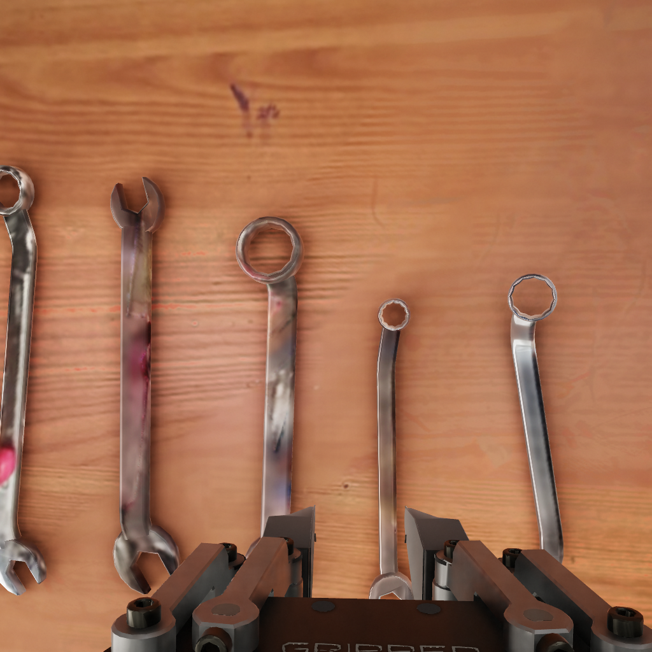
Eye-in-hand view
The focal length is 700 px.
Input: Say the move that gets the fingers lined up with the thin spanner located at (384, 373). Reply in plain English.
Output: The gripper is lined up with the thin spanner located at (384, 373) once it moves 1.3 cm to the right and 3.7 cm up.
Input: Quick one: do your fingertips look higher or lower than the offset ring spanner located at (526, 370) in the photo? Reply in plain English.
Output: The fingertips are lower in the photo.
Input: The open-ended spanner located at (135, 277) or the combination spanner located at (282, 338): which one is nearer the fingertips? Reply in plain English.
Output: Of the open-ended spanner located at (135, 277) and the combination spanner located at (282, 338), the one with less distance to the fingertips is the combination spanner.
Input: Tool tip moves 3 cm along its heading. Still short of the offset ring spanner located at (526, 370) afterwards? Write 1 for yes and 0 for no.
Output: 1
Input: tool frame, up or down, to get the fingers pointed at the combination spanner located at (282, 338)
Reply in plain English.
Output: In the gripper frame, pointing straight at the combination spanner located at (282, 338) requires the gripper to move up.
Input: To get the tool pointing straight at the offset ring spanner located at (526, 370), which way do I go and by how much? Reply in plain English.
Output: In the plane at right angles to the fingers, the tool must move to align with the offset ring spanner located at (526, 370) by 7.1 cm to the right and 4.0 cm up.
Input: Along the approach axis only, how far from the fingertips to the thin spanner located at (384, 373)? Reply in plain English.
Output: Moving straight along its axis, the tool tip reaches the level of the thin spanner located at (384, 373) after 7.1 cm.
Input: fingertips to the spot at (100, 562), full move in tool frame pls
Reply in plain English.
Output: In the end effector's own frame, reaching the spot at (100, 562) takes a move of 11.8 cm to the left, 5.5 cm down and 9.6 cm forward.
